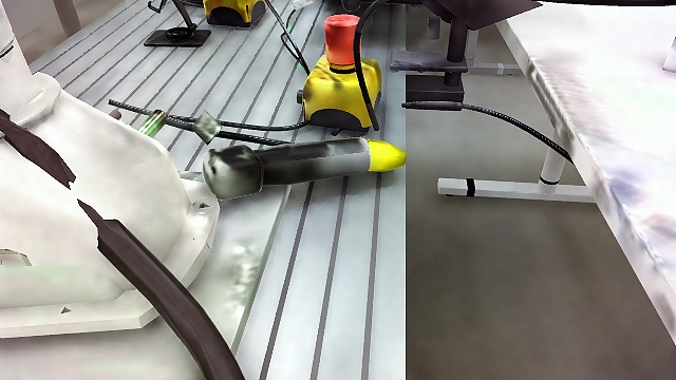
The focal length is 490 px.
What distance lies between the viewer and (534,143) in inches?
72.16

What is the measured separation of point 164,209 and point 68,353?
10.1 centimetres

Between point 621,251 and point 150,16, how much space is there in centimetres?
132.2

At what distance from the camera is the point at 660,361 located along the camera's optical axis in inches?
43.50

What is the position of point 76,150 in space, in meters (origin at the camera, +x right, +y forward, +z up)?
(-0.156, 0.294, 0.024)

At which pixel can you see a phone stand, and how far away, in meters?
(177, 40), 0.713 meters

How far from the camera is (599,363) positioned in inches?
43.38

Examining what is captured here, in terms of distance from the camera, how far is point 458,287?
128.1 centimetres

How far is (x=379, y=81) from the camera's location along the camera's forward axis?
535 millimetres

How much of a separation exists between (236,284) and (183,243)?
47 mm

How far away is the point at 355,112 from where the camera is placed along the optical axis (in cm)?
49.9

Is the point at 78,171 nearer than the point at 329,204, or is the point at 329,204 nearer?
the point at 78,171

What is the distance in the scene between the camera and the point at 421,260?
136.0 centimetres

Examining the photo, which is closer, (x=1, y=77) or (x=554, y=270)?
(x=1, y=77)

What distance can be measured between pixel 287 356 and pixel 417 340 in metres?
0.911

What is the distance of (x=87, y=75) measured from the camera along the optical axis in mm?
633

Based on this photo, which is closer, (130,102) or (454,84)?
(130,102)

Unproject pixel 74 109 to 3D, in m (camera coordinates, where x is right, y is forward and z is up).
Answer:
(-0.168, 0.314, 0.051)
